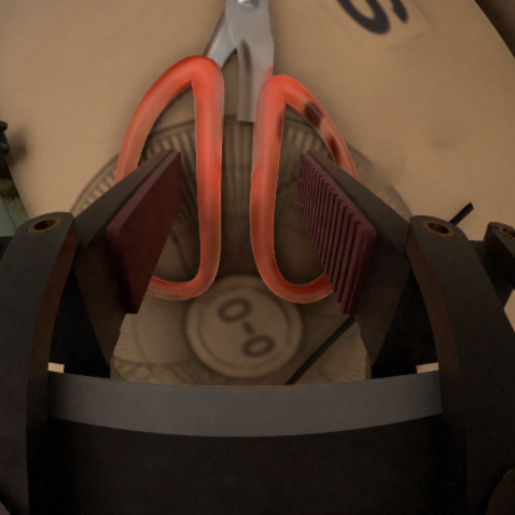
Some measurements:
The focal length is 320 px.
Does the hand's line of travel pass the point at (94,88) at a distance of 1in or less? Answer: No.
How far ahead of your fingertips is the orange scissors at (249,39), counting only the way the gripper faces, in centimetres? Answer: 2.7
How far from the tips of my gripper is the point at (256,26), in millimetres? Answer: 71
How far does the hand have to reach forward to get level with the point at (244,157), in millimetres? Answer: 16
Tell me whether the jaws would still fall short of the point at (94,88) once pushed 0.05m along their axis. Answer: No.
